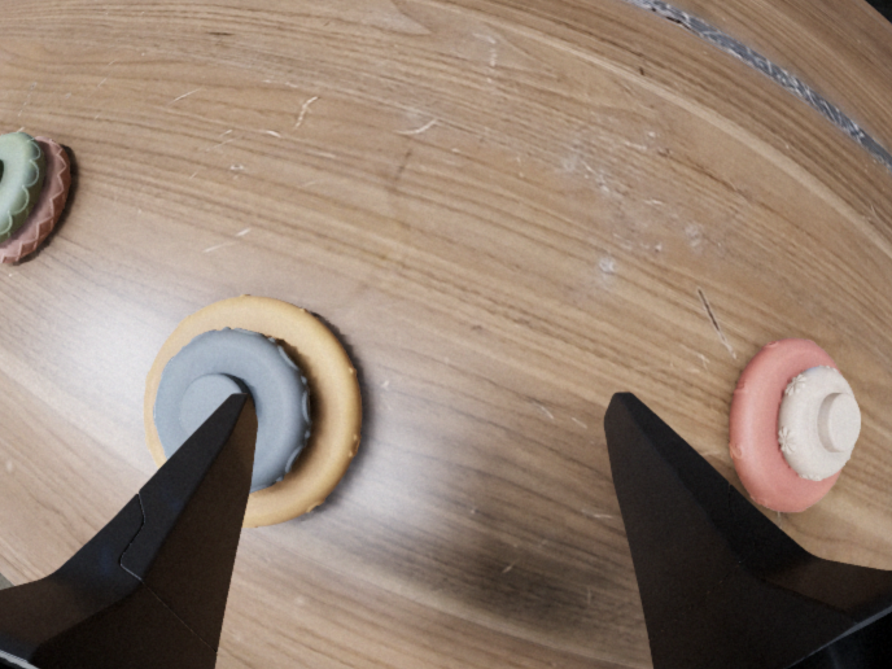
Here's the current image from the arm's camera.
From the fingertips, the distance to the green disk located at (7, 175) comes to 244 mm.
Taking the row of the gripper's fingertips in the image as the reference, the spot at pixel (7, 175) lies above it.
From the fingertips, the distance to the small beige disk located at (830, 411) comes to 179 mm.
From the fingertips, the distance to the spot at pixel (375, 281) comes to 107 mm.
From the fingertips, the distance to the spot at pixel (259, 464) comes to 80 mm.
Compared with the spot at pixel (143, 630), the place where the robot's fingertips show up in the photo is higher.
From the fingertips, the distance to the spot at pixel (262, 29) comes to 245 mm.
